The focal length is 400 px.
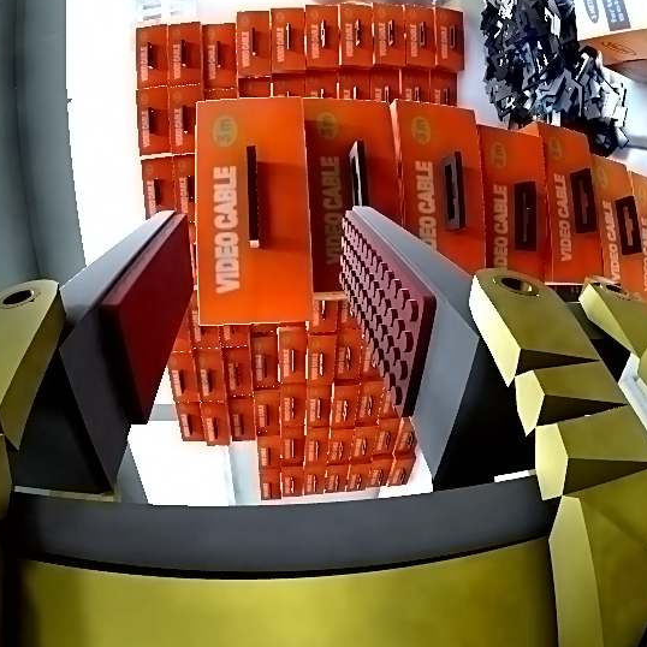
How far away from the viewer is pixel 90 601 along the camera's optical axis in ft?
0.048

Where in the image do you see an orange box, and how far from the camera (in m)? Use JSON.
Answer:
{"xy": [267, 150], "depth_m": 0.155}

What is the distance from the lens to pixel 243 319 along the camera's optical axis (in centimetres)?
15.5

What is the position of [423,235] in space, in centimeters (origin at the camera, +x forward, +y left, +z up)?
(19.0, -5.0, 4.3)

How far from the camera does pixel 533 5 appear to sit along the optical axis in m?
0.278

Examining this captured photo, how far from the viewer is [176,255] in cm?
8.4

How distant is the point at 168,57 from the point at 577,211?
52.0cm

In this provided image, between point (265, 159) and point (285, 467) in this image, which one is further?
point (285, 467)

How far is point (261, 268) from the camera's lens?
0.156 m

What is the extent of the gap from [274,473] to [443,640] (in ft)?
2.710

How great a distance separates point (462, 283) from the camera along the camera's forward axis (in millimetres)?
57

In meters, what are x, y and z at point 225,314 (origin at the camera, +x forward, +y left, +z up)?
(0.154, 0.038, 0.004)

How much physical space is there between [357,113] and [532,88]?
0.281 m

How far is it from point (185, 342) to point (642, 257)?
596mm

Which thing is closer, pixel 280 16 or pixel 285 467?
pixel 280 16

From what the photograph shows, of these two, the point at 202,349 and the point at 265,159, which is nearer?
the point at 265,159

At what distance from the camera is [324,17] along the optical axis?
447 mm

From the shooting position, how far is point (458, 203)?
17.5 cm
